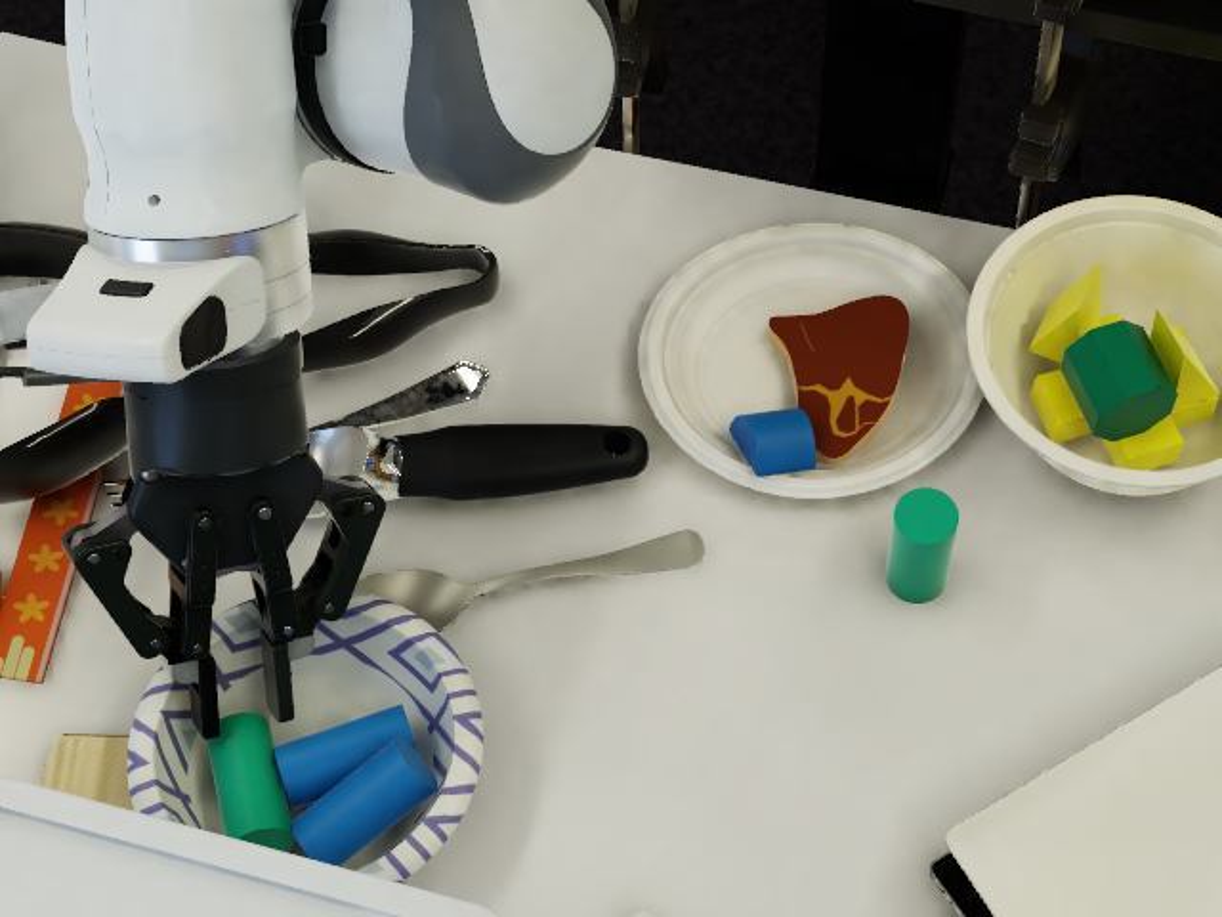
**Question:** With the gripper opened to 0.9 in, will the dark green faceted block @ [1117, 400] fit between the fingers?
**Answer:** Nope.

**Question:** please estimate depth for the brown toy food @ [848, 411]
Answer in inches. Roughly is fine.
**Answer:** 47

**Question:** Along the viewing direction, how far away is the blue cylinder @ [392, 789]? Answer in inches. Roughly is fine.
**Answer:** 42

